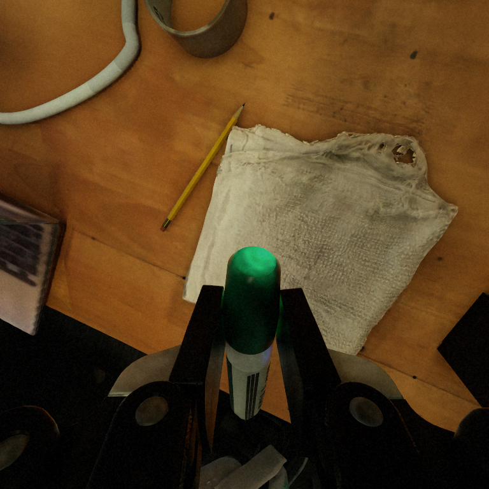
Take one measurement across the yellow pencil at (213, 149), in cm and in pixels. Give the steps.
Physical span ~ 17.7 cm
Endpoints: (162, 231), (244, 103)
Apparent span = sqrt((244 - 162)**2 + (231 - 103)**2) = 152 px
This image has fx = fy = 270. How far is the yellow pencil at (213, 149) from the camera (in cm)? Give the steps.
Depth = focal length * physical span / apparent span = 270 * 17.7 / 152 = 31.4 cm
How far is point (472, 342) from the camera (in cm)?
26.0
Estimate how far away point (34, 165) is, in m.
0.367
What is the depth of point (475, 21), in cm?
23.1
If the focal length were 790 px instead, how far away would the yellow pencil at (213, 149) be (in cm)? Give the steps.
Depth = focal length * physical span / apparent span = 790 * 17.7 / 152 = 92.0 cm
